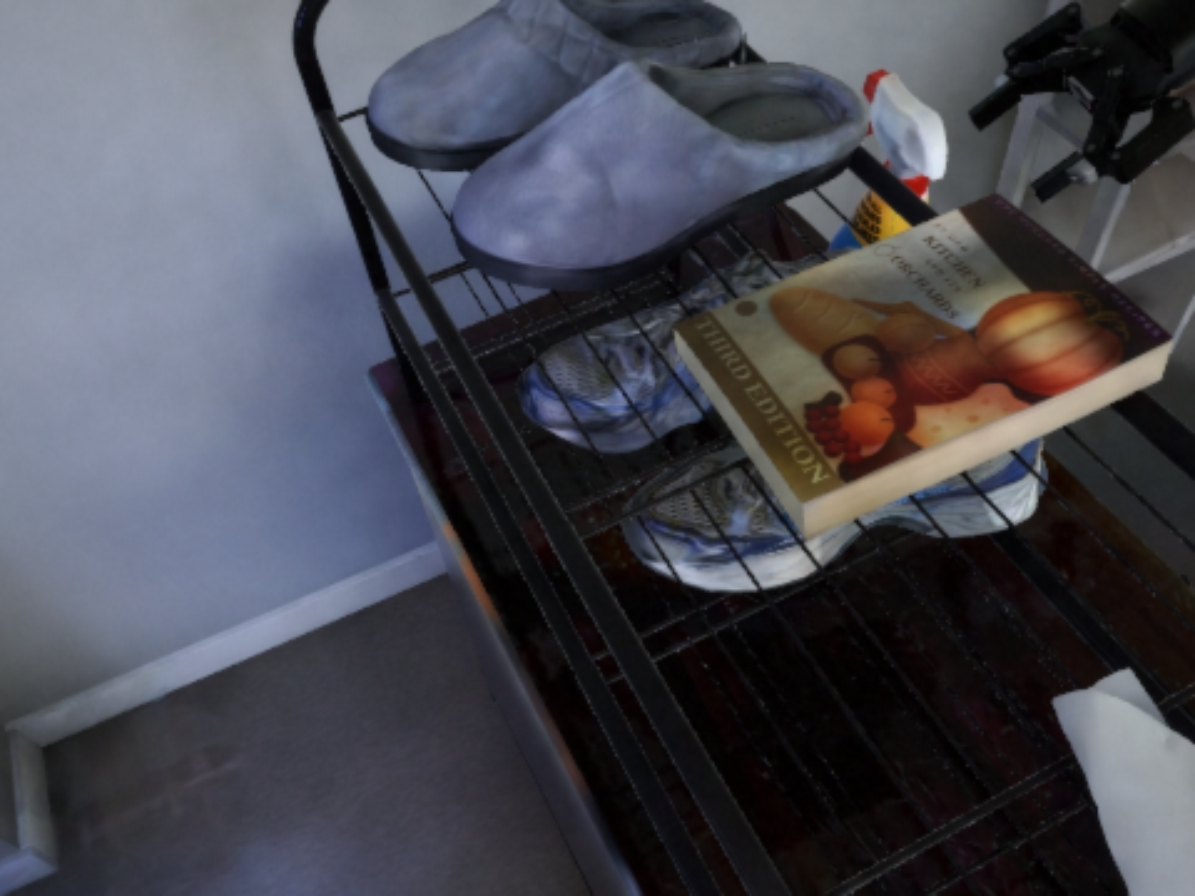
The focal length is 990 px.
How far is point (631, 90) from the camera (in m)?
0.54
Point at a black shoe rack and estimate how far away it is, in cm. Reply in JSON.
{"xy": [334, 140], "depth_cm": 67.6}
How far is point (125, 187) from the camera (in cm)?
101.4
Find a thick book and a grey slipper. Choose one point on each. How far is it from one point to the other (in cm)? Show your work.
Thick book: pixel (840, 354), depth ≈ 49.1 cm
Grey slipper: pixel (641, 148), depth ≈ 53.9 cm
Gap across the image ≈ 15.1 cm
Depth gap = 53.9 − 49.1 = 4.8 cm
Total distance = √(gap across the image² + depth gap²) = √(15.1² + 4.8²) = 15.8 cm
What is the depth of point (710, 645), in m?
0.77
